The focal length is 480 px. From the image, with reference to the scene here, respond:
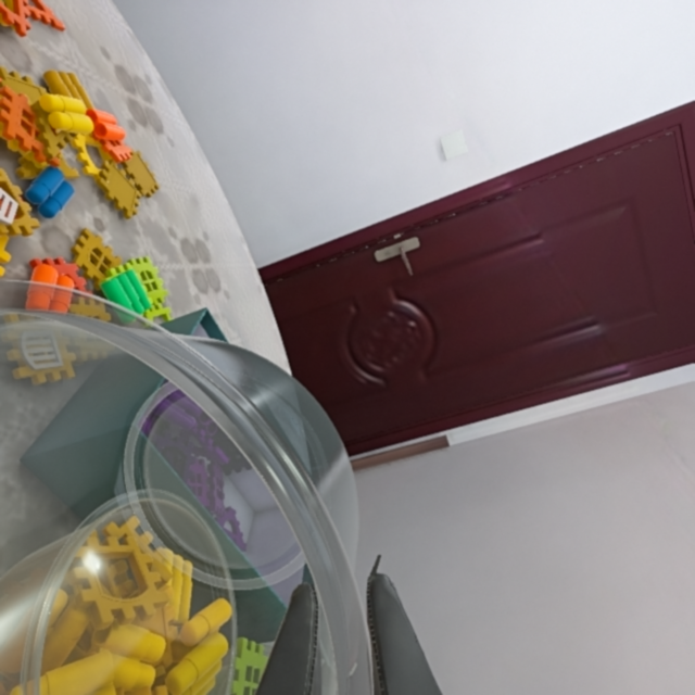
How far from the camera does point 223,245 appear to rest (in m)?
0.763

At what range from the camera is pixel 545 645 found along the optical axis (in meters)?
1.189

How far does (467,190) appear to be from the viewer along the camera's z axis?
6.163ft

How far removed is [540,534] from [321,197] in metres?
1.481

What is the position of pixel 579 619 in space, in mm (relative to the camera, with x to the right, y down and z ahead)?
(591, 693, 1220)

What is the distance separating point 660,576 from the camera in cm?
124.9

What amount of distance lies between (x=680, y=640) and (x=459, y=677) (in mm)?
512

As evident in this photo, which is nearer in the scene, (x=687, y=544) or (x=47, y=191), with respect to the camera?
(x=47, y=191)

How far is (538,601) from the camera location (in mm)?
1313

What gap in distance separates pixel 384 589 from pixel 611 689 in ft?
4.324

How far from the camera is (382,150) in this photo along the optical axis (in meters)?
1.882

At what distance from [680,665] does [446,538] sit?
2.426 ft

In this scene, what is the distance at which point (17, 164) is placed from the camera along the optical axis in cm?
41.6

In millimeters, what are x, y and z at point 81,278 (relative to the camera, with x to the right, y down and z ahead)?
(-242, -63, 436)

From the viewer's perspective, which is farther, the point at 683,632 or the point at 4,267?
the point at 683,632

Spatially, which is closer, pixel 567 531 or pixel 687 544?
pixel 687 544

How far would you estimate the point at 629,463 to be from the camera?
5.548ft
